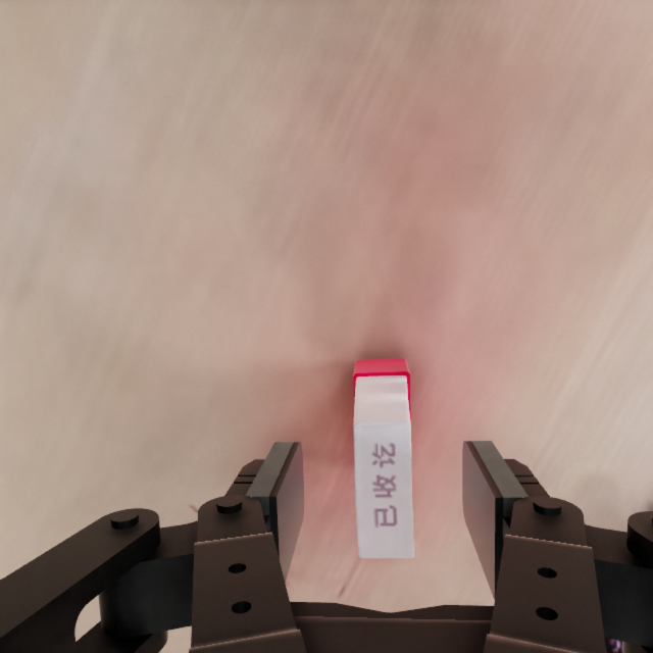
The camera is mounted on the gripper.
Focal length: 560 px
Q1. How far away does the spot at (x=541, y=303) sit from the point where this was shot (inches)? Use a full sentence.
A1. From the viewpoint of this photo, the spot at (x=541, y=303) is 7.3 in away.

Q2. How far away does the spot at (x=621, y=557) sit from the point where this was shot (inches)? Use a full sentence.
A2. From the viewpoint of this photo, the spot at (x=621, y=557) is 3.8 in away.

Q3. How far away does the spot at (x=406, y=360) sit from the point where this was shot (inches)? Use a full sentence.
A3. From the viewpoint of this photo, the spot at (x=406, y=360) is 7.6 in away.

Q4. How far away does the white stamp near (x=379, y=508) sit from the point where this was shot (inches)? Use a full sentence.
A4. From the viewpoint of this photo, the white stamp near (x=379, y=508) is 5.2 in away.

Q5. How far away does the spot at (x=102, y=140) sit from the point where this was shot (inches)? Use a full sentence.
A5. From the viewpoint of this photo, the spot at (x=102, y=140) is 7.5 in away.

